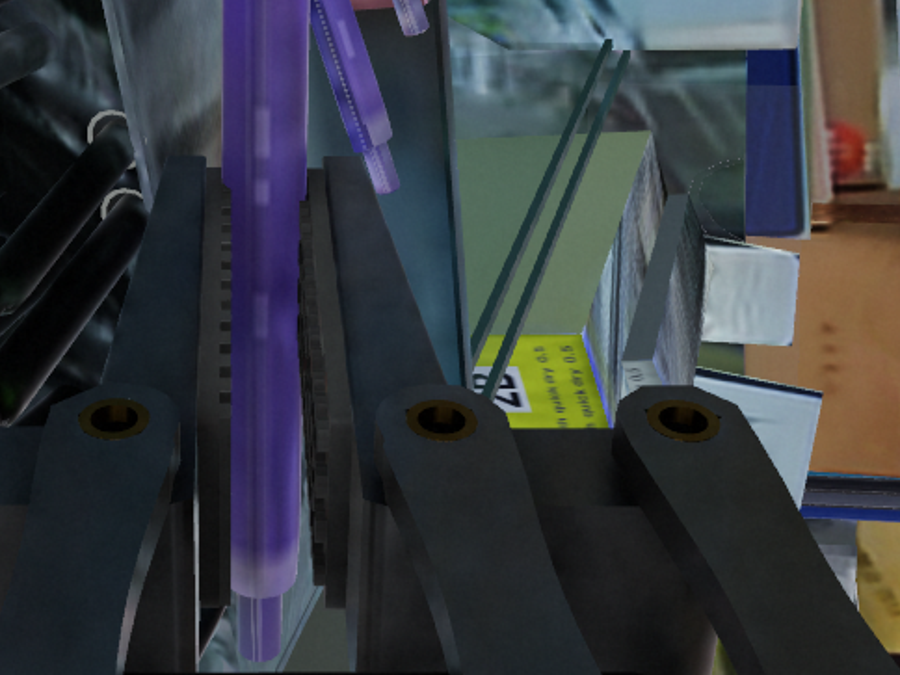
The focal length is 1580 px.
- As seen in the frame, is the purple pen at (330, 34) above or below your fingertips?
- Above.
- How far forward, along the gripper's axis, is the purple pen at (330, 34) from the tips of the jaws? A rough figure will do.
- 0.17 m.
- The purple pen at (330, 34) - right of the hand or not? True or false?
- True.
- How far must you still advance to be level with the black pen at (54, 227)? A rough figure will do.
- 0.10 m.
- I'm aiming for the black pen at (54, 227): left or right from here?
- Left.
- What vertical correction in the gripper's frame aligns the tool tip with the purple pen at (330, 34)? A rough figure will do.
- Down 0.03 m.
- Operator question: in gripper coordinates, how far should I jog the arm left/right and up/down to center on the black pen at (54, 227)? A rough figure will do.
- Left 0.04 m, down 0.05 m.
